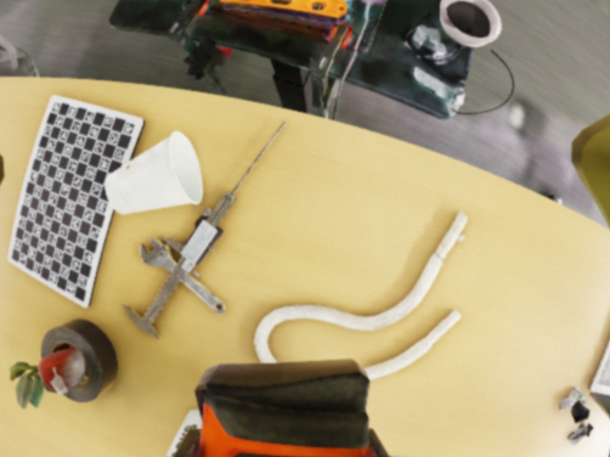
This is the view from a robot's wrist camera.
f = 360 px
- Say whether the arm needs to shift left or right to align with the plush radish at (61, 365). Tell me briefly.
- Left, judging by the image.
- The white rope at (402, 310) sideways from the fingers: how far? Round it. Tell me briefly.
- It comes to 15 centimeters to the right.
- how do i move the hand so it points straight at the cup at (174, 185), left/right and up/down
Round it. Use a full sentence.
- The move is 12 centimeters to the left and 18 centimeters up.
- Determine if the end effector, advanced 46 centimeters along its pointing direction, would still be short of the cup. Reply YES or NO.
- NO
- how about the white rope at (402, 310), up or down from the tool axis in the gripper cam? Tell me briefly.
- Go up.
- gripper pushed 60 centimeters where it points... still short of the plush radish? Reply YES or NO.
- NO
